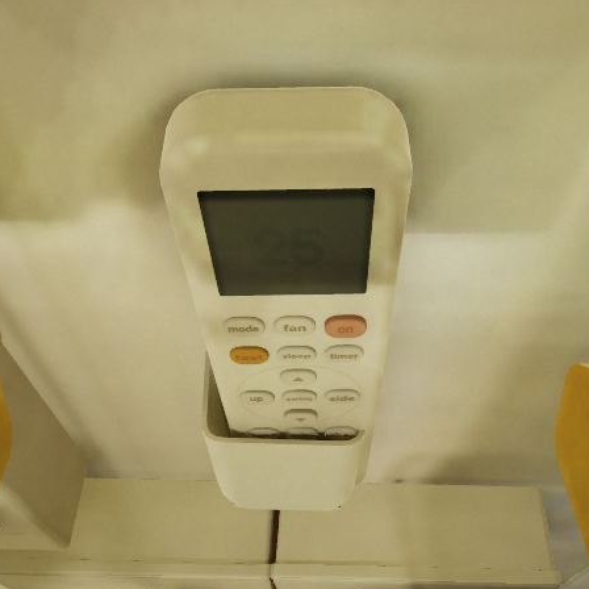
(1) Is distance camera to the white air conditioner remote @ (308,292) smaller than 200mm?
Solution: Yes
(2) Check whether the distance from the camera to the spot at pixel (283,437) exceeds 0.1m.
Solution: Yes
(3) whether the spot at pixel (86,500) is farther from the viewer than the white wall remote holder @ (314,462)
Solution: Yes
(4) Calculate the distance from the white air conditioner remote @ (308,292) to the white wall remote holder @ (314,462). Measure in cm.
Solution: Approx. 8cm
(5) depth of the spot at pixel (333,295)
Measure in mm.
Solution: Approx. 148mm
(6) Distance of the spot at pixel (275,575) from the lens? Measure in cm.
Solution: Approx. 28cm
